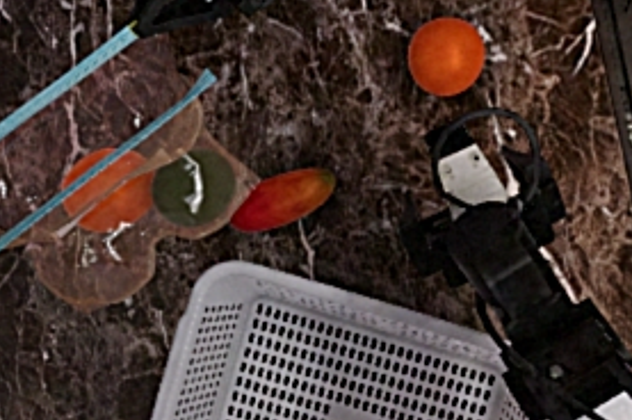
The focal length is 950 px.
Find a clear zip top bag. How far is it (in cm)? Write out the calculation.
Location: (160, 106)
Edge pixels: (29, 102), (155, 267)
Size in pixels = sqrt((155 - 29)^2 + (267 - 102)^2) = 208 px
Real size ≈ 16.6 cm
Depth = focal length * real size / size in pixels = 950 * 16.6 / 208 = 75.8 cm
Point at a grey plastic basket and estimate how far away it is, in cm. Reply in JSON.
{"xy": [245, 286], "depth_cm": 94.3}
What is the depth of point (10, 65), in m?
1.03
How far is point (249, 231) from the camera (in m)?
0.96
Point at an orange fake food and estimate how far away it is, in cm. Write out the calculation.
Location: (434, 51)
Edge pixels: (446, 18), (446, 95)
Size in pixels = 95 - 18 = 77 px
Real size ≈ 7.4 cm
Depth = focal length * real size / size in pixels = 950 * 7.4 / 77 = 91.3 cm
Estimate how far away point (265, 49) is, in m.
0.99
